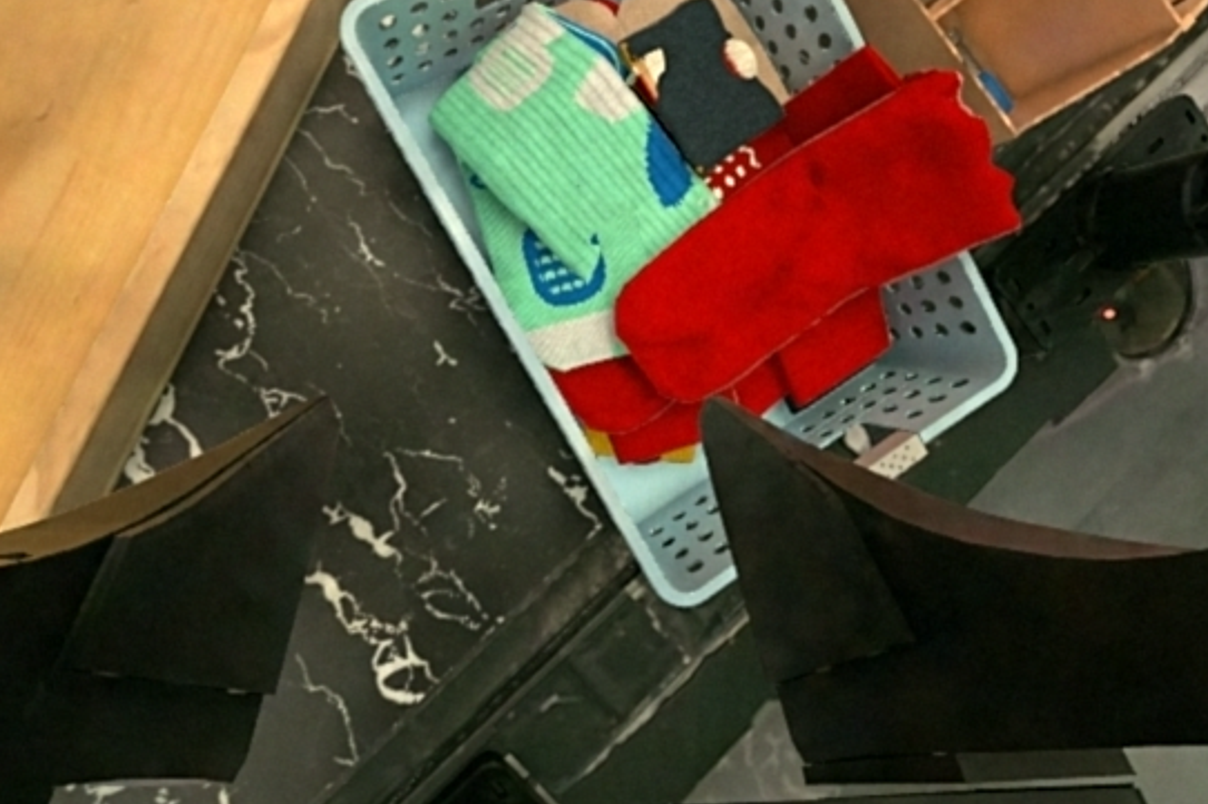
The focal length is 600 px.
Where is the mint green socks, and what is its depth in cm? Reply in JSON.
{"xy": [582, 199], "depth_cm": 28.6}
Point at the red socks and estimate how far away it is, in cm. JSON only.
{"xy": [943, 185], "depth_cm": 25.5}
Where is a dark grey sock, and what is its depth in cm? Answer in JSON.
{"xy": [687, 67], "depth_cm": 28.5}
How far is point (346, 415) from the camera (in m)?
0.32
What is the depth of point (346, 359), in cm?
31.7
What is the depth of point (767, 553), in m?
0.12
